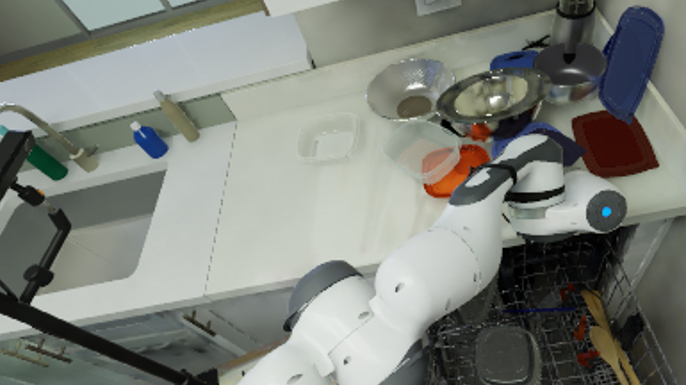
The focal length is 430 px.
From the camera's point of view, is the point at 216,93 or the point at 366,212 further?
the point at 216,93

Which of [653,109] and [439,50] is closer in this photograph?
[653,109]

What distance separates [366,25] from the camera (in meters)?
1.232

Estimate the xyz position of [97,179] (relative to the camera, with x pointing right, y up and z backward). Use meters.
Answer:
(-0.819, 0.046, -1.542)

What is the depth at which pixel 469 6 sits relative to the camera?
3.874ft

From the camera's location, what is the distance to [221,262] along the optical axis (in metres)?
1.143

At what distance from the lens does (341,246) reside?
1.057m

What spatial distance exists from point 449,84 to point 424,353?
88.2 centimetres

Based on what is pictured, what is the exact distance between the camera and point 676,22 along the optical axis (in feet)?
2.599

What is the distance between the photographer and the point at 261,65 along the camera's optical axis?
1338 mm

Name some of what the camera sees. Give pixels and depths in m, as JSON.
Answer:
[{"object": "red lid", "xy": [626, 141], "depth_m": 0.962}, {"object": "small metal bowl", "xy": [565, 81], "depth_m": 1.150}, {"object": "translucent plastic container", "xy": [417, 139], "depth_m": 1.178}]

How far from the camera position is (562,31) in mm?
1095

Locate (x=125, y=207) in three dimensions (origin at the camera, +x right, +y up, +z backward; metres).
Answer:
(-0.791, -0.056, -1.675)

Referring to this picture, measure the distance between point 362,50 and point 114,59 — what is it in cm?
94.2

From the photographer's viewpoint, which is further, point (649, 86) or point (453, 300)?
point (649, 86)

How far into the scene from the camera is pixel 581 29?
106.9 centimetres

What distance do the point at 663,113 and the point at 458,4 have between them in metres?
0.596

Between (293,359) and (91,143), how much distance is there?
1.380 metres
